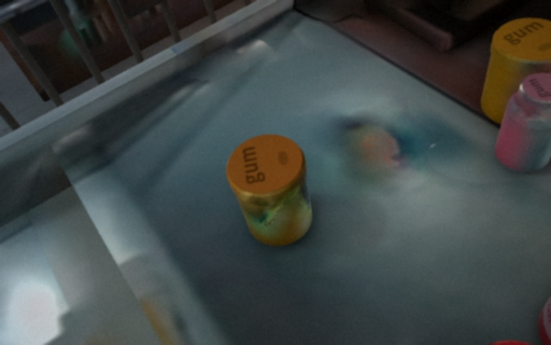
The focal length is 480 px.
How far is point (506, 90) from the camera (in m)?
0.45
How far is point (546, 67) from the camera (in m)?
0.42
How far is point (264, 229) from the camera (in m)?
0.41
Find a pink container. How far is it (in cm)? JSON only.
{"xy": [524, 135], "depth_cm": 40.9}
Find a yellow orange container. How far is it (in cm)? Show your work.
Location: (281, 228)
Edge pixels: (247, 225), (310, 206)
Apparent span = √((310 - 247)² + (225 - 206)²) = 66 px
Physical span ≈ 5.9 cm
Depth = focal length · physical span / apparent span = 480 · 5.9 / 66 = 42.9 cm
